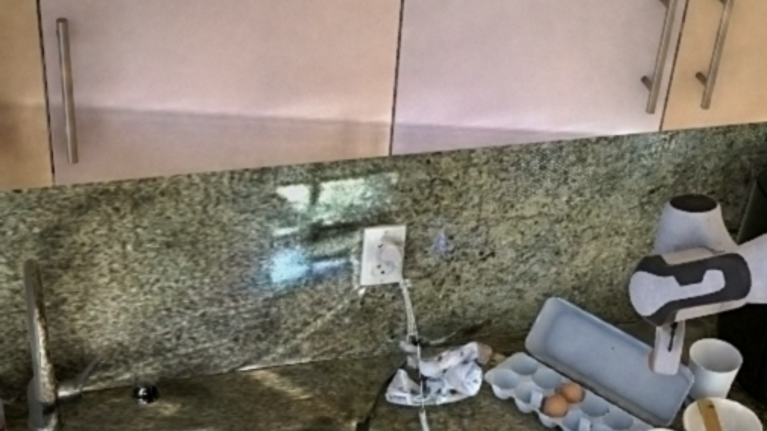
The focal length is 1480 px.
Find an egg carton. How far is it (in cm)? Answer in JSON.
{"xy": [561, 330], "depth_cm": 250.0}
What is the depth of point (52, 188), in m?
2.095
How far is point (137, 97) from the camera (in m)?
1.710
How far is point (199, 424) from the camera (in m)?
2.315
